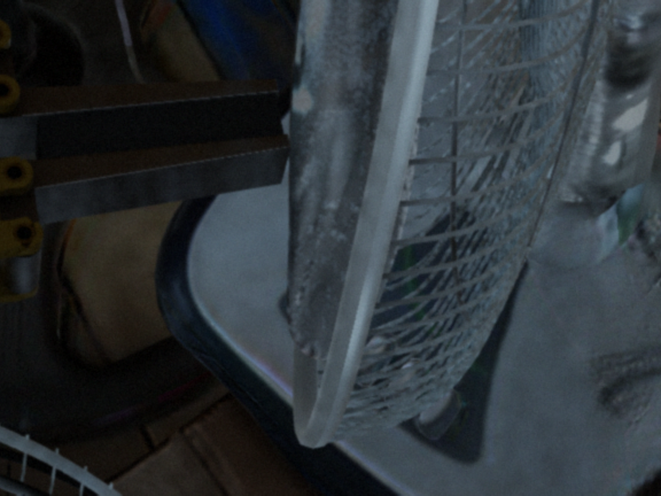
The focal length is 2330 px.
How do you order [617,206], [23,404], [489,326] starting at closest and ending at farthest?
[489,326] < [617,206] < [23,404]

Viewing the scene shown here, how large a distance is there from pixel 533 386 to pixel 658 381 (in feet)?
0.200

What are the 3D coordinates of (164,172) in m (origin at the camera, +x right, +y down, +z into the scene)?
(-0.046, -0.021, 0.638)

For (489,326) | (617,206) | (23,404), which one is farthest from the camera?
(23,404)

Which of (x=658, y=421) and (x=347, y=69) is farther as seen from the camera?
(x=658, y=421)

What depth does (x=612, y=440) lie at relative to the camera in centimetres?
107.2

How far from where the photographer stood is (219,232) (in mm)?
1116

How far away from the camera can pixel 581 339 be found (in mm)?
1074

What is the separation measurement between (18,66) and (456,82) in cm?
78.9

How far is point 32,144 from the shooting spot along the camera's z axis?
651mm

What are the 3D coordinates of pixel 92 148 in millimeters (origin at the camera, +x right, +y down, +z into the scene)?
(-65, -27, 636)

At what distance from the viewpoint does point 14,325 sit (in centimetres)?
170.9

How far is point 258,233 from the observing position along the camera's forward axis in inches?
43.63

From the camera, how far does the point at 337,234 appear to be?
77.8 centimetres

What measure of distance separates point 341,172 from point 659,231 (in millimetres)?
367

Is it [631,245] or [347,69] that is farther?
[631,245]

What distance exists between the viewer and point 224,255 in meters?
1.109

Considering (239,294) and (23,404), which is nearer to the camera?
(239,294)

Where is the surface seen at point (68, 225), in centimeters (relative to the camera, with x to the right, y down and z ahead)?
(-19.5, -1.7, 172.5)

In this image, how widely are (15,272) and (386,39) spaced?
196mm

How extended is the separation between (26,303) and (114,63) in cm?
19.1

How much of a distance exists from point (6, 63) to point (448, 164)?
47.5cm

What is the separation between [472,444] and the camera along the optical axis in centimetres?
106.8
